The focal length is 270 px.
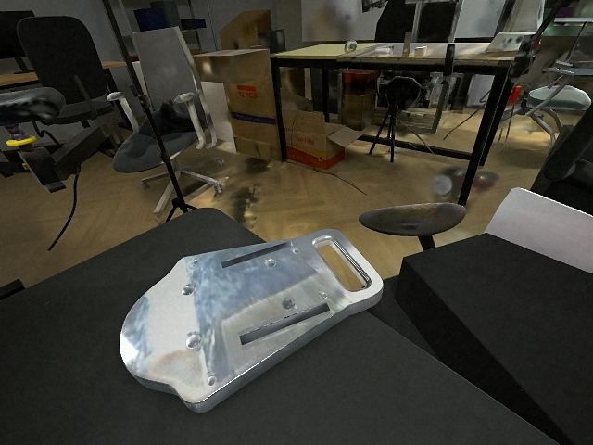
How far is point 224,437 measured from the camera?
0.223 meters

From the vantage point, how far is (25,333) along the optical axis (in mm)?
314

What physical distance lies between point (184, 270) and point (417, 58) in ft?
5.286

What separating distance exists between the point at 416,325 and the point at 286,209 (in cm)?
130.7

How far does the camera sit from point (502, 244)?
55.9cm

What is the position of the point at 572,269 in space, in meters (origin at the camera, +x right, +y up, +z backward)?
(0.499, -0.085, -0.497)

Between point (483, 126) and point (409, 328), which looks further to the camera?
point (483, 126)

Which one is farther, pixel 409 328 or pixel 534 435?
pixel 409 328

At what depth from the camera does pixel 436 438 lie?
21.3cm

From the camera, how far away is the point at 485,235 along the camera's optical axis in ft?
1.911

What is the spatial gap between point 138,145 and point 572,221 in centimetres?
193.7

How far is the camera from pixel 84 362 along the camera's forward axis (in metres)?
0.281

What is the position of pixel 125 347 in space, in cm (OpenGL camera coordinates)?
(-16.8, -12.3, -27.0)

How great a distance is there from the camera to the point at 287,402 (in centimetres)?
24.0

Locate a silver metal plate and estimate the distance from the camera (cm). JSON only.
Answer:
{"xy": [220, 293], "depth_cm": 31.6}

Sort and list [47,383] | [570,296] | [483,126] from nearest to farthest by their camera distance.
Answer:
[47,383]
[570,296]
[483,126]

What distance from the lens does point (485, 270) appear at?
508mm

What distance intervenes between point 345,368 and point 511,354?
0.949 ft
